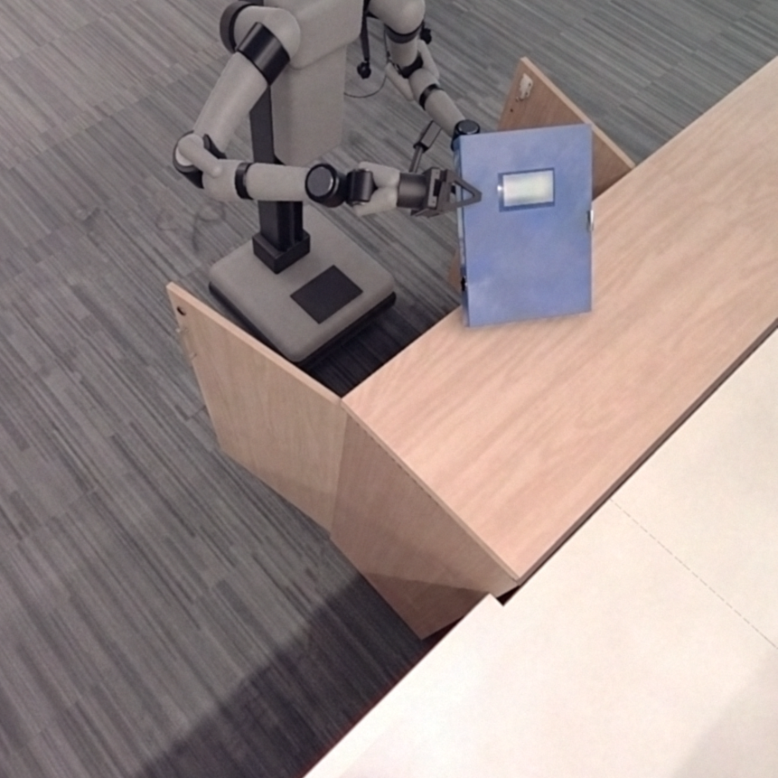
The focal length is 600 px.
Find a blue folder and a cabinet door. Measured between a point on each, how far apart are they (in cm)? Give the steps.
Blue folder: at (504, 276), depth ≈ 105.7 cm
Cabinet door: at (254, 383), depth ≈ 125.8 cm
Offset in the image plane ≈ 49.3 cm
Depth offset = 125.8 - 105.7 = 20.1 cm
Straight-line distance = √(offset in the image plane² + depth offset²) = √(49.3² + 20.1²) = 53.2 cm
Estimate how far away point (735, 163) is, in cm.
129.1
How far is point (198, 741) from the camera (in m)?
1.621
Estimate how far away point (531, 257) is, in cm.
105.5
